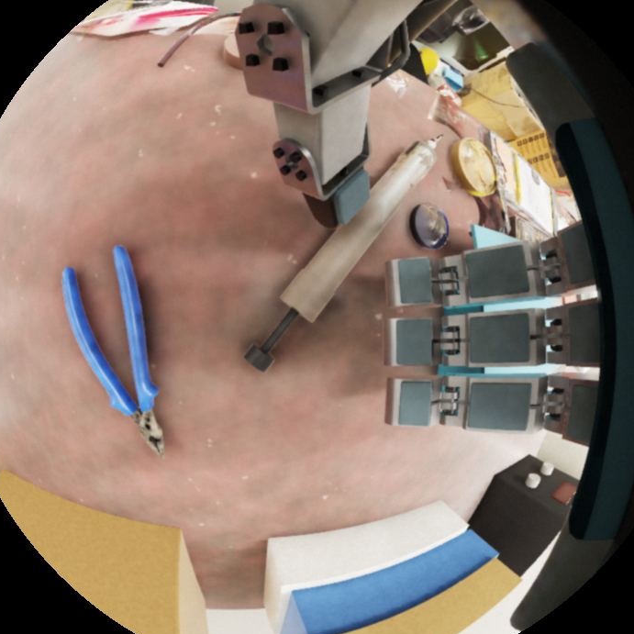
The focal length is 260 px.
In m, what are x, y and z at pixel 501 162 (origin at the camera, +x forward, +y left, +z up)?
(0.173, -0.176, 0.147)

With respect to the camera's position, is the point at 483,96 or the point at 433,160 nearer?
the point at 433,160

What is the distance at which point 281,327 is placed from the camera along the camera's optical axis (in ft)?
0.419

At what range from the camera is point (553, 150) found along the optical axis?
68.4 cm

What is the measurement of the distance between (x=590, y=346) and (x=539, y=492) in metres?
0.318

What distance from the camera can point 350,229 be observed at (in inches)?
4.94

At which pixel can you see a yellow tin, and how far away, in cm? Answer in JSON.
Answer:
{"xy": [468, 158], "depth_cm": 15.7}

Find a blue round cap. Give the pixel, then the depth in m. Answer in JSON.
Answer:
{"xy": [428, 228], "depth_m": 0.154}

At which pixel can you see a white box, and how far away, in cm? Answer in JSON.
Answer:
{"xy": [394, 539], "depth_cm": 16.6}

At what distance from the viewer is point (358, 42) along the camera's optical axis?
0.123 feet

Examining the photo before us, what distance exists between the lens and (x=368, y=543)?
0.161m

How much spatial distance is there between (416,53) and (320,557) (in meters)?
1.143

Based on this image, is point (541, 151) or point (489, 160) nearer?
point (489, 160)

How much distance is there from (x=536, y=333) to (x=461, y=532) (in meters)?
0.233

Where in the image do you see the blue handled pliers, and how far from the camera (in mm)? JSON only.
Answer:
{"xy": [68, 283], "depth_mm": 91}

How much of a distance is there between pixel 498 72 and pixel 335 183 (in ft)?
5.399

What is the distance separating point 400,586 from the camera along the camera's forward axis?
0.386 ft

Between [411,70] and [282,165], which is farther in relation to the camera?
[411,70]

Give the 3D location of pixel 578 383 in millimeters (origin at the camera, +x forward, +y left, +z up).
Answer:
(63, -103, -28)

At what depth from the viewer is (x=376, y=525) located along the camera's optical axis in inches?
7.27

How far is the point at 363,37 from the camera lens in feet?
0.117
